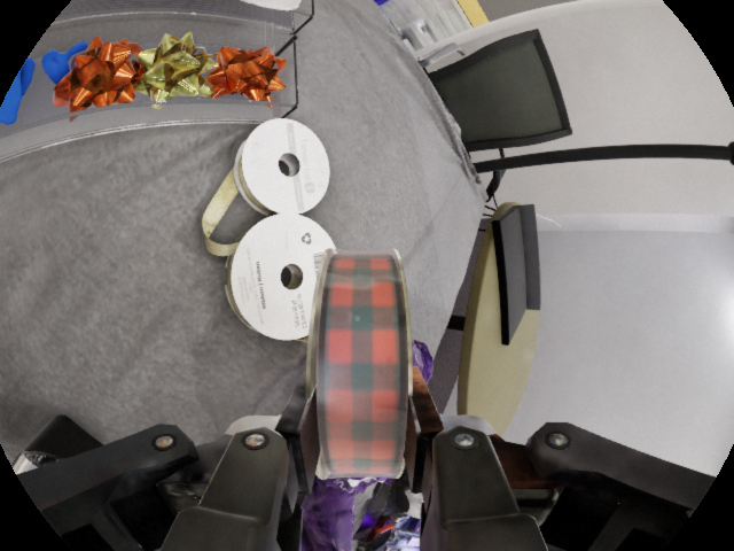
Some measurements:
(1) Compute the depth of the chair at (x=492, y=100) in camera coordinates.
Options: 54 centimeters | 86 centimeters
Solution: 86 centimeters
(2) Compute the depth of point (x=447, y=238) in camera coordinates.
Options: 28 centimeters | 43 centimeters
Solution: 43 centimeters
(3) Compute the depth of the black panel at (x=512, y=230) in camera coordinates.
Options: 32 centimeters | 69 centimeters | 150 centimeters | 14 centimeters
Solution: 69 centimeters
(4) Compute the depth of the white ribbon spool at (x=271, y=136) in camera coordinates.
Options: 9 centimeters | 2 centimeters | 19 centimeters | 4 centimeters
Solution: 19 centimeters
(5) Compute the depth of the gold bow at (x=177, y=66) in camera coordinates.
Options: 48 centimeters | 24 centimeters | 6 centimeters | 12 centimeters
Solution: 12 centimeters
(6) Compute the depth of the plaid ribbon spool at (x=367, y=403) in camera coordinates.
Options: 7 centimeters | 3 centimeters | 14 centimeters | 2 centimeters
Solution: 7 centimeters
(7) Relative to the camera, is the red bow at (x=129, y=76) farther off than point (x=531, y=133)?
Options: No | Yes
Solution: No
